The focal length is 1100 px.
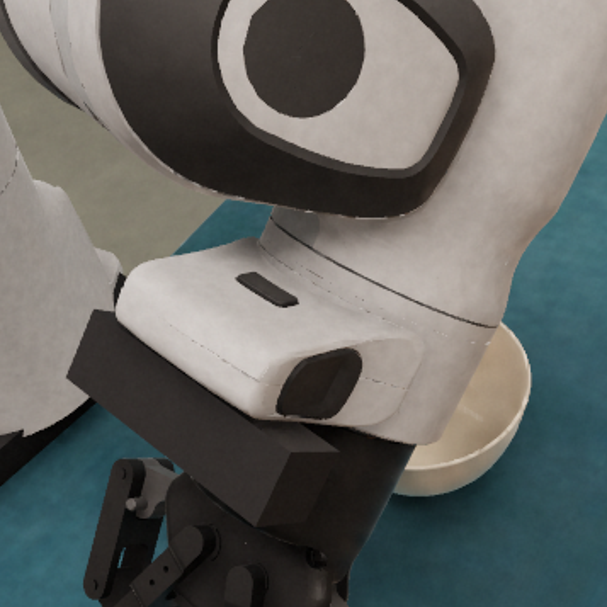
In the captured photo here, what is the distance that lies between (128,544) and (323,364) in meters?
0.159

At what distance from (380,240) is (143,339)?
7.8 cm

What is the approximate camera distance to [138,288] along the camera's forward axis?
0.333m

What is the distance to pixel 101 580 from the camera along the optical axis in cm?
43.3

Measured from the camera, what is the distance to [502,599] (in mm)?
548

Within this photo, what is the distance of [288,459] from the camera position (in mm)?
306

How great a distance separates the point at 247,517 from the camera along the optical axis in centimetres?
31.2

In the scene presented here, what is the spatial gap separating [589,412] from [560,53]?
0.332 metres

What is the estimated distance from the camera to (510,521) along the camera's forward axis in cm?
57.9

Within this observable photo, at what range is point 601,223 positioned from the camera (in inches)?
28.60

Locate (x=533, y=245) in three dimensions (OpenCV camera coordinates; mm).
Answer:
(151, -37, 721)

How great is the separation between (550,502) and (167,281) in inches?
12.88

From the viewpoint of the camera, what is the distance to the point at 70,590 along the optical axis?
23.08 inches

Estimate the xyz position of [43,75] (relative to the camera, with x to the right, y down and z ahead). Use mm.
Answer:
(-89, -77, 392)

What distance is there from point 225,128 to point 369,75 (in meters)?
0.041

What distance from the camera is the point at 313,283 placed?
0.348 m

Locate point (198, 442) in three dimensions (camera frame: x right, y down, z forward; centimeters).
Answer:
(-3.1, 4.2, 32.6)

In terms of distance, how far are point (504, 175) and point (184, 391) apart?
0.384ft
